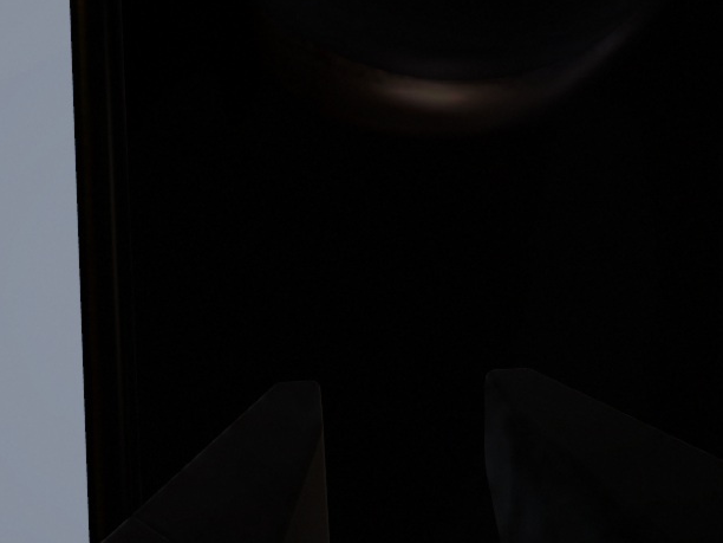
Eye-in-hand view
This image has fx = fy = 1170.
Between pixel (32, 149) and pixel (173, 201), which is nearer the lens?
pixel (32, 149)
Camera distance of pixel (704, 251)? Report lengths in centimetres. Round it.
21 cm
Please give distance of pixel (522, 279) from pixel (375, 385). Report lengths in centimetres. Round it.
3 cm
